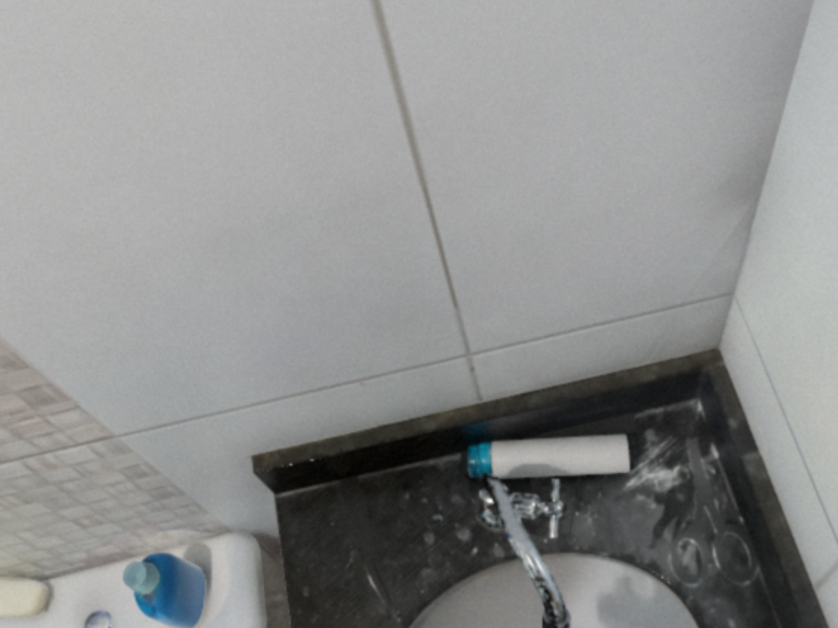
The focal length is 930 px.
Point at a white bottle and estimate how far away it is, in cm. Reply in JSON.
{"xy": [523, 460], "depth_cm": 97.1}
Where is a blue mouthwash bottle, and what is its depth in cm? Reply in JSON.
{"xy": [181, 585], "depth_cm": 105.9}
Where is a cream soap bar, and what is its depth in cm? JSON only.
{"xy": [29, 597], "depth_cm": 113.2}
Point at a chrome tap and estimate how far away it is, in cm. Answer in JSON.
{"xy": [523, 506], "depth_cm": 93.8}
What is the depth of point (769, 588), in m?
0.905
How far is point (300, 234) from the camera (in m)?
0.665
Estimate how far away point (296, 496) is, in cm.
103.3
